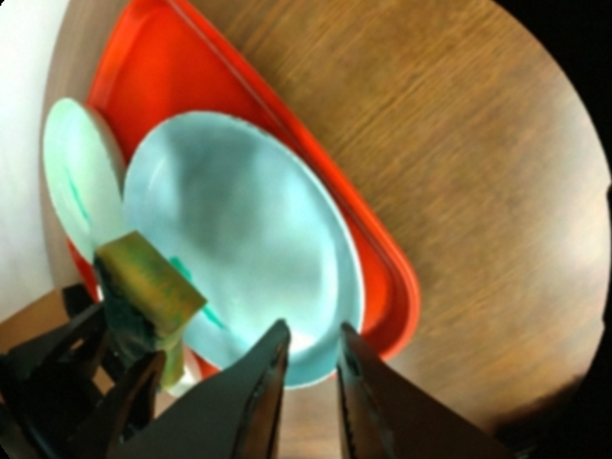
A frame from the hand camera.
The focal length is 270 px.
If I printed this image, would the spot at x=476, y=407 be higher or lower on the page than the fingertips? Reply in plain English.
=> The spot at x=476, y=407 is lower in the image.
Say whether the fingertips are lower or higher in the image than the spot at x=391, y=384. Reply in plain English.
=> In the image, the fingertips appear higher than the spot at x=391, y=384.
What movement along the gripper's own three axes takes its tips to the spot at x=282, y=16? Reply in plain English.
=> Seen from the gripper's frame, the fingertips reach the spot at x=282, y=16 by moving 17 mm to the left, 133 mm up and 63 mm forward.
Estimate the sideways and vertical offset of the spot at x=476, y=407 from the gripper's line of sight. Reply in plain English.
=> For a straight-on approach to the spot at x=476, y=407, shift the end effector 118 mm to the right and 103 mm down.
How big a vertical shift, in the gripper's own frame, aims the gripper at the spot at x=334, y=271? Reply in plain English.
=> Relative to where the jaws point in the wrist view, the spot at x=334, y=271 is 2 mm up.
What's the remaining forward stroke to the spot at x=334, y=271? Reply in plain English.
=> Counting only the direction the gripper points, the spot at x=334, y=271 is ahead of the jaw tips by 43 mm.
